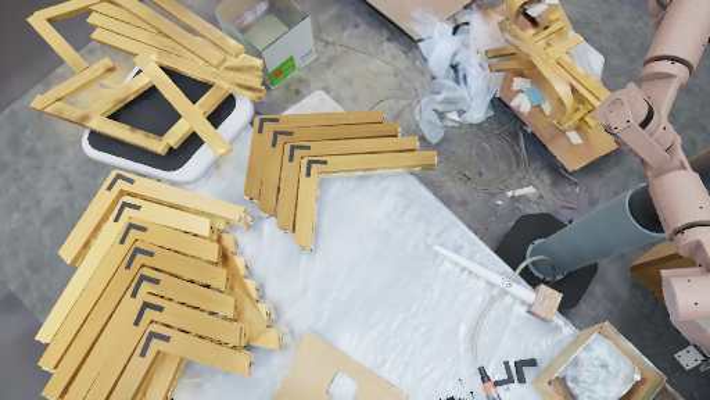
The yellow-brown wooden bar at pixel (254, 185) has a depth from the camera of 1.30 metres.
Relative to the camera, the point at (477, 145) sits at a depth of 2.25 metres.
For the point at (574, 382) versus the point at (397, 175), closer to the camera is the point at (574, 382).
